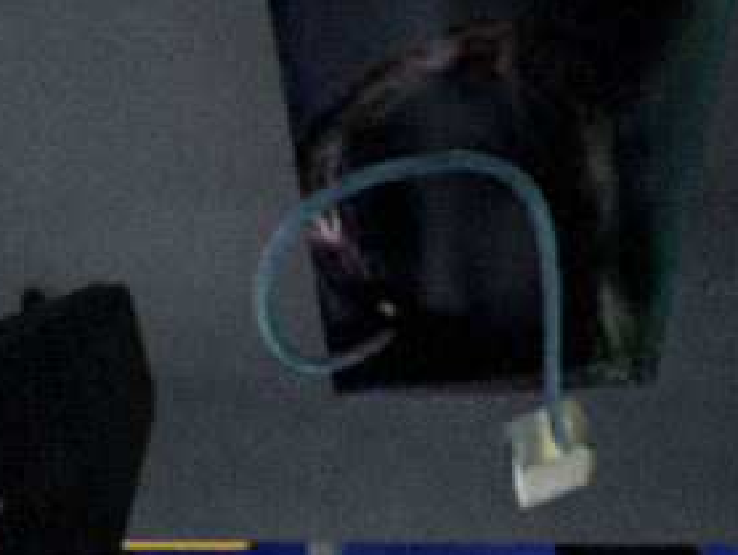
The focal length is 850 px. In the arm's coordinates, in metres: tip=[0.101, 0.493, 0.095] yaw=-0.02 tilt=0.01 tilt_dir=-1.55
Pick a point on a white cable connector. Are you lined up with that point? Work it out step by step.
White cable connector: at (542, 439)
Going straight down, the gripper lands at: (526, 206)
Gap right in the picture ≈ 0.004 m
Gap up in the picture ≈ -0.045 m
Picture right, in the arm's axes = (cos(yaw), sin(yaw)) = (cos(-0.02), sin(-0.02)) = (1.000, -0.020)
Picture up, in the arm's axes = (-sin(yaw), cos(yaw)) = (0.020, 1.000)
Move = gap right × picture right + gap up × picture up = 0.004 × (1.000, -0.020) + (-0.045) × (0.020, 1.000) = (0.003, -0.045) m
Goal = tip + move = (0.101, 0.493) + (0.003, -0.045) = (0.104, 0.448) m
Length of the move = √(0.003² + (-0.045)²) = 0.045 m
Lined up (within 0.02 m)? 0.045 ≥ 0.02, so no
